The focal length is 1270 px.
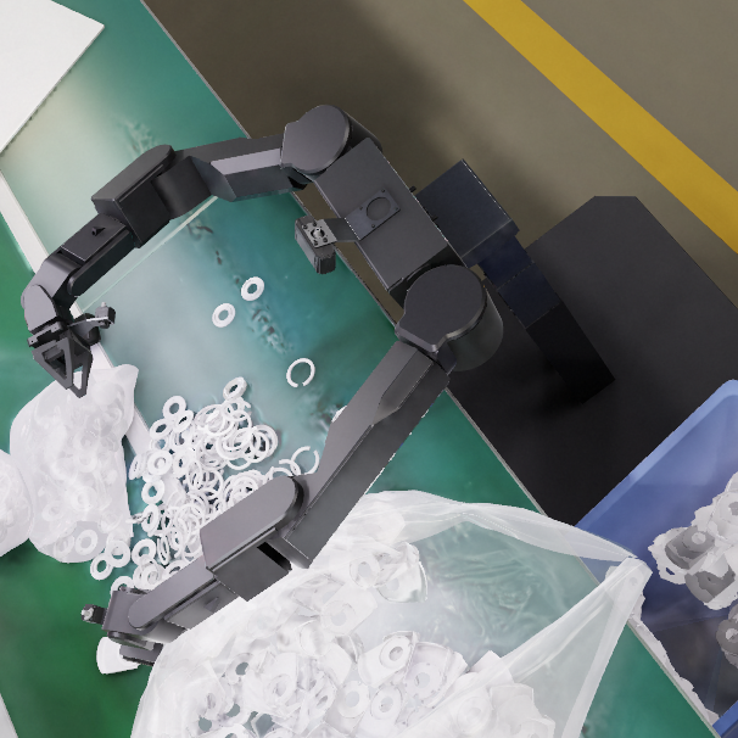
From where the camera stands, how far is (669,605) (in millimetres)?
2211

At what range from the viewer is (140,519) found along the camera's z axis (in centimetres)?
210.6

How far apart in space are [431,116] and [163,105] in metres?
0.906

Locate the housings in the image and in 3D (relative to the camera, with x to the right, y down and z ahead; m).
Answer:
(711, 568), at (0.574, 0.334, 2.130)

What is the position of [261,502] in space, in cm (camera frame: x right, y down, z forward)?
(-14.8, 18.2, 173.7)

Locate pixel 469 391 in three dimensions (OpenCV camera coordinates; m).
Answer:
(0.204, 0.046, 2.579)

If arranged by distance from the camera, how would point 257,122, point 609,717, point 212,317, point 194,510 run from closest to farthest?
point 609,717
point 194,510
point 212,317
point 257,122

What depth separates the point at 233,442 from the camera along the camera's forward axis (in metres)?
2.095

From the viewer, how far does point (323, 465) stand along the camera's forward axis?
1740mm

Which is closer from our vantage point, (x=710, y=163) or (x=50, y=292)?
(x=50, y=292)

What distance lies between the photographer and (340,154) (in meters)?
1.973

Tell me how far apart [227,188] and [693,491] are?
954 millimetres

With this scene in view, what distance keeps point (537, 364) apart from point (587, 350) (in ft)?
0.742

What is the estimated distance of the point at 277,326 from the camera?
7.168 ft

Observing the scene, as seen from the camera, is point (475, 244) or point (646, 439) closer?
point (475, 244)

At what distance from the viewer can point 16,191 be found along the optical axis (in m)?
2.616

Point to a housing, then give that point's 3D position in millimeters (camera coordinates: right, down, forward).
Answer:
(370, 670), at (3, 430, 1813)

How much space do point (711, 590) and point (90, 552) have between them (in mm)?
1050

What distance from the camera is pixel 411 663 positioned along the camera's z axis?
179.2 centimetres
